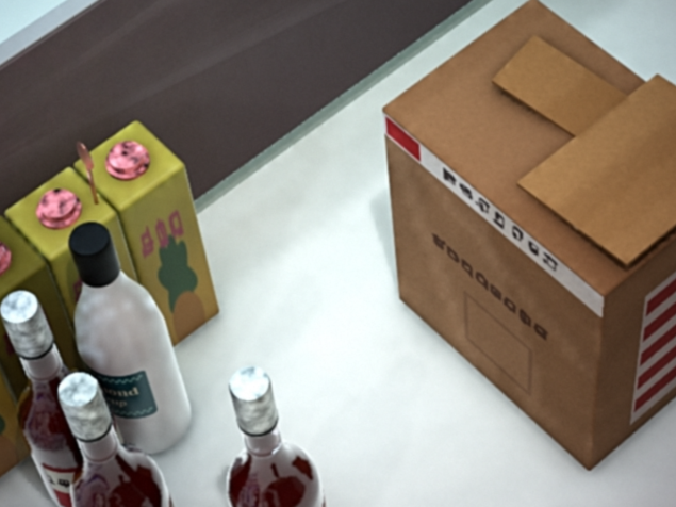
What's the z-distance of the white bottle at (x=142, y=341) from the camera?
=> 1.49 metres or so.
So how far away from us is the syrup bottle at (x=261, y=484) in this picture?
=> I'd estimate 1.42 metres.
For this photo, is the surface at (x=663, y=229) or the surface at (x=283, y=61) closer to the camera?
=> Should be the surface at (x=663, y=229).
